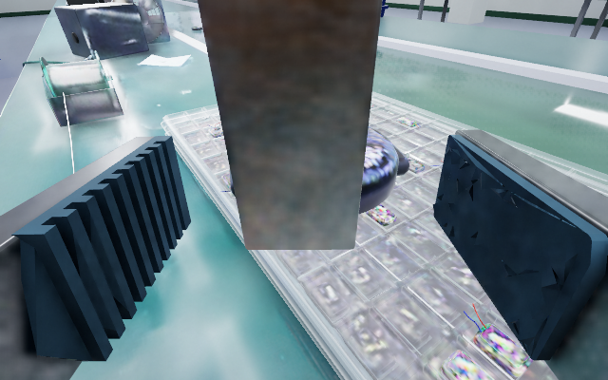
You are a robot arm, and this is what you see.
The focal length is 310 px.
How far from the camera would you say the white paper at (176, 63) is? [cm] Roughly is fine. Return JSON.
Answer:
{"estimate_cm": 73}
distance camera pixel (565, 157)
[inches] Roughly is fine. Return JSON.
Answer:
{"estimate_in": 15}
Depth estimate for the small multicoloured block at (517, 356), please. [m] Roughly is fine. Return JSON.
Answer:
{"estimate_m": 0.15}
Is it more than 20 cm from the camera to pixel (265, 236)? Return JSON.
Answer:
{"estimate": false}
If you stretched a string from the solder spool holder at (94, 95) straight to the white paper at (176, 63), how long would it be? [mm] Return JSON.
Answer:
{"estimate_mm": 333}
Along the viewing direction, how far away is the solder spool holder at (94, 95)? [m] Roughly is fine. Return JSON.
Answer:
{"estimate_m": 0.44}
